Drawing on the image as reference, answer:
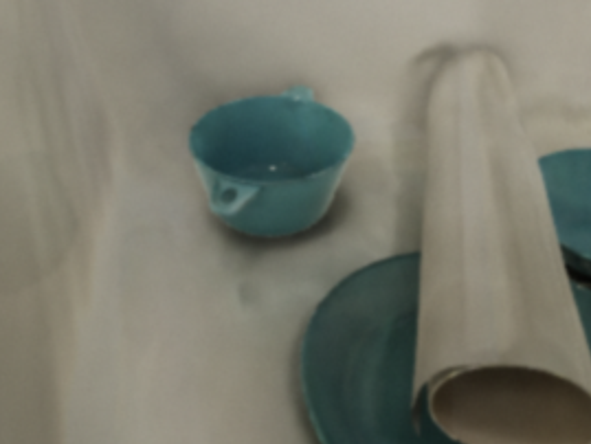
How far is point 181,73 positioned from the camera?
1.046 feet

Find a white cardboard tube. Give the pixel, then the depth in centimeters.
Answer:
[508,357], 13.4 centimeters

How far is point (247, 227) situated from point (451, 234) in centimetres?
12.2

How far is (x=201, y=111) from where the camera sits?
13.22 inches

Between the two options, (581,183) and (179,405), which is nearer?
(179,405)

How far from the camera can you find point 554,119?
38.0cm

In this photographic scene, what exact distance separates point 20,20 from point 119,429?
0.533 ft

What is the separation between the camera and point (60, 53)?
20.7cm

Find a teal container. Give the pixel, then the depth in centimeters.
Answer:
(238, 157), 32.3 centimeters

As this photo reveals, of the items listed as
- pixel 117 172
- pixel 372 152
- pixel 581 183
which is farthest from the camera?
pixel 372 152

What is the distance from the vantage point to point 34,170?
156 mm

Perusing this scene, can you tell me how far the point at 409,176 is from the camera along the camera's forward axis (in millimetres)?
335

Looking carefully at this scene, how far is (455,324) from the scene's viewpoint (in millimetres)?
149

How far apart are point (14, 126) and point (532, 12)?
0.341 meters

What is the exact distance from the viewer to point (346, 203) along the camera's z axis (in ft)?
1.025

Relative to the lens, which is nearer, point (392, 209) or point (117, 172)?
point (117, 172)

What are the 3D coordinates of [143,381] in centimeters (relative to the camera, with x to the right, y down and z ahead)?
(-6.6, 6.9, 19.2)

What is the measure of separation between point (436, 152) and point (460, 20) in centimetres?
13.4

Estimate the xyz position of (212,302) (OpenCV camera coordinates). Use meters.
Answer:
(-0.045, 0.043, 0.242)
